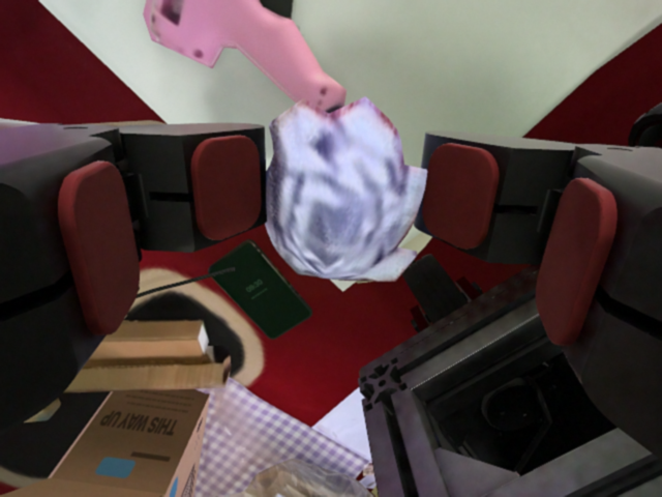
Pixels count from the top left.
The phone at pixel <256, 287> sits 520 mm from the camera.
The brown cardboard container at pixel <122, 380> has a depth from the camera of 522 mm.
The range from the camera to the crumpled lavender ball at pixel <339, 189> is 132 mm.
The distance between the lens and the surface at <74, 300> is 68 mm.
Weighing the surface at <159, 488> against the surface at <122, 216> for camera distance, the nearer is the surface at <122, 216>.
